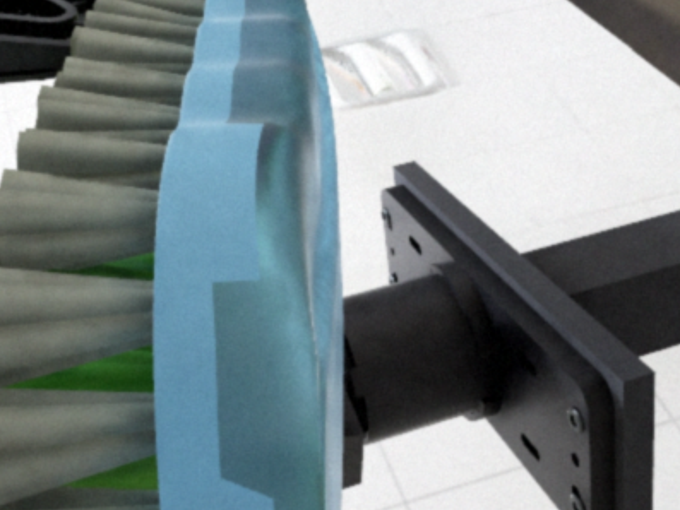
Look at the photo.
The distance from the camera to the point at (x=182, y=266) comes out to 88 millimeters.
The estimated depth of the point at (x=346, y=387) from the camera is 411 millimeters.
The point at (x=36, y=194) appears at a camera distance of 97 millimeters.
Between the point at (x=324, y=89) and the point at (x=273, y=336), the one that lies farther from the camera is the point at (x=324, y=89).
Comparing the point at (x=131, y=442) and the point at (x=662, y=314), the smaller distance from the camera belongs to the point at (x=131, y=442).
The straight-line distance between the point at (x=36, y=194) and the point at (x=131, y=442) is 25 millimeters.
